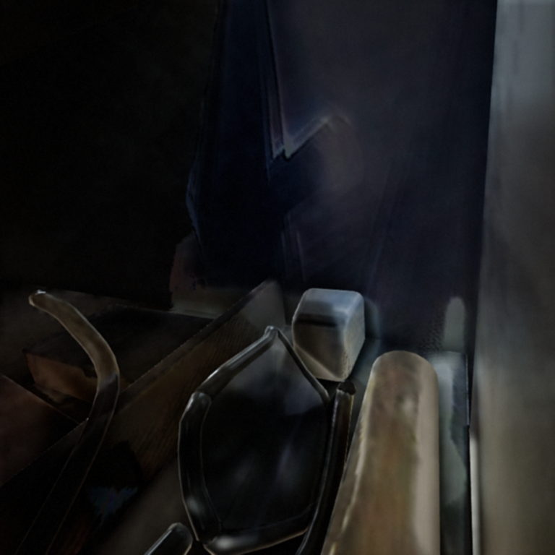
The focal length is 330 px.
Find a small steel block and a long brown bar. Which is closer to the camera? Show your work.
Small steel block: pixel (317, 339), depth ≈ 9.0 cm
Long brown bar: pixel (400, 412), depth ≈ 6.2 cm
Depths: 6.2 < 9.0
Closer: long brown bar
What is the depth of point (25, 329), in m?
0.153
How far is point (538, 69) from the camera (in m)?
0.030
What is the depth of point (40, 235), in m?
0.193
